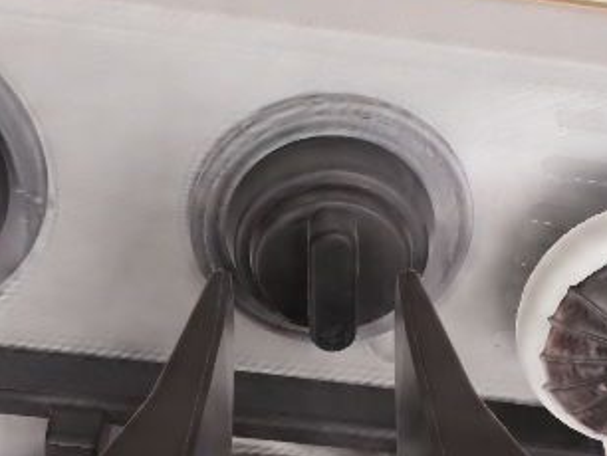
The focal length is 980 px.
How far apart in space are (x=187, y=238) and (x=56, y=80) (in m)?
0.036

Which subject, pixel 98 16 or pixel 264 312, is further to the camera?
pixel 264 312

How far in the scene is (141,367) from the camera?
7.35 inches

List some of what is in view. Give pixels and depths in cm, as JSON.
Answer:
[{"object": "stove knob", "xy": [302, 262], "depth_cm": 15.9}]

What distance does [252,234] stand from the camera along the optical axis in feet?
0.528

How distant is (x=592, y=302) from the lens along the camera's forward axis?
15.2 cm

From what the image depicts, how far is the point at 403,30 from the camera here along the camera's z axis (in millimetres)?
155

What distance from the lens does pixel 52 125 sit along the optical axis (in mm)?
163

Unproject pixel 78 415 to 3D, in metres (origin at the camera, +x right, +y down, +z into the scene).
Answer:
(-0.041, 0.034, 0.180)

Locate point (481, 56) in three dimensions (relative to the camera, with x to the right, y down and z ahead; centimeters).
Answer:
(2.8, -2.7, 15.6)

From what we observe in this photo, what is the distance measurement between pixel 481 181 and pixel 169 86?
55 mm

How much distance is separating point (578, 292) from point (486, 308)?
0.102 feet

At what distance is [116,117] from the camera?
16.2 centimetres

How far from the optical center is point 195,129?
0.536ft

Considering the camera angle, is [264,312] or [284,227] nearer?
[284,227]

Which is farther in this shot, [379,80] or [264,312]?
[264,312]

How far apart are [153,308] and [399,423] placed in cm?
6.2

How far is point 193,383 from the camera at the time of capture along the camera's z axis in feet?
0.390
